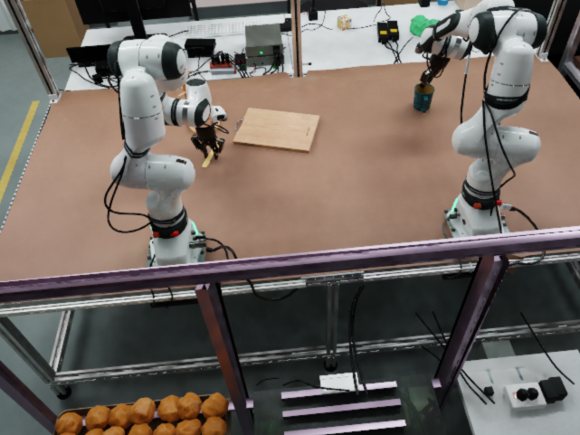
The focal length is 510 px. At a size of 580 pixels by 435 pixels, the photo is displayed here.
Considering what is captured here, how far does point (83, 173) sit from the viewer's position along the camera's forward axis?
2084 millimetres

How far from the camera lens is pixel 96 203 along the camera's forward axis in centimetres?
197.0

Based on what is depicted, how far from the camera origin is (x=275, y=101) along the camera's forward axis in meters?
2.34

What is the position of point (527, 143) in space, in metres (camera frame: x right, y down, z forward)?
(0.699, -0.219, 1.499)

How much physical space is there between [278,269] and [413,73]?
1642 mm

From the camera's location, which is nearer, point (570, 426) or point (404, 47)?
point (570, 426)

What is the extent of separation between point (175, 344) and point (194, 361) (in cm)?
26.6

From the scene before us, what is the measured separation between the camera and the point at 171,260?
1.68 metres

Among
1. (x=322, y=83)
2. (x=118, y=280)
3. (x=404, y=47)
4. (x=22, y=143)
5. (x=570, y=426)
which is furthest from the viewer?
(x=22, y=143)

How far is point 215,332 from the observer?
129.6cm

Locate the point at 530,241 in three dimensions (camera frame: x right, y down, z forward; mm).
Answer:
(543, 55, 1152)

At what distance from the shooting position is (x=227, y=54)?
2.51 m

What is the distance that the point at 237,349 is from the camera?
92.54 inches

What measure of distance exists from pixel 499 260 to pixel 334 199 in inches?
32.97

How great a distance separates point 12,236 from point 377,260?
1.41 metres

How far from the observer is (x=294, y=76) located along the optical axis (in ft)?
8.03

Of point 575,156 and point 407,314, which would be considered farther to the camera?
point 407,314
